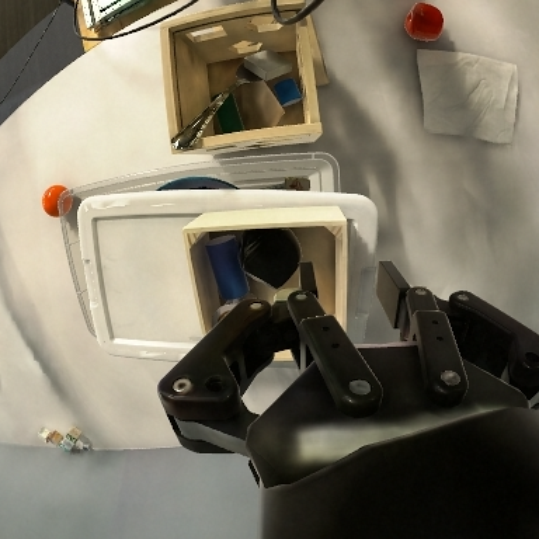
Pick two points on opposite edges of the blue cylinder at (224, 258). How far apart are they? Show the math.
Physical size ≈ 6.0 cm
Opposite edges: (218, 237), (236, 298)
Size in pixels = √((236 − 218)² + (298 − 237)²) = 64 px
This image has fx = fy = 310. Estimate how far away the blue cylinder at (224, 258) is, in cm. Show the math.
Distance = focal length × physical size ÷ size in pixels = 310 × 6.0 ÷ 64 = 29.1 cm
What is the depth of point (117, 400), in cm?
53.8
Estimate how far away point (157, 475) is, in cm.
49.8
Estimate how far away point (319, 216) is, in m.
0.24
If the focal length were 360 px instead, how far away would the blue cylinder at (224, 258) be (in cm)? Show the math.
Distance = focal length × physical size ÷ size in pixels = 360 × 6.0 ÷ 64 = 33.8 cm
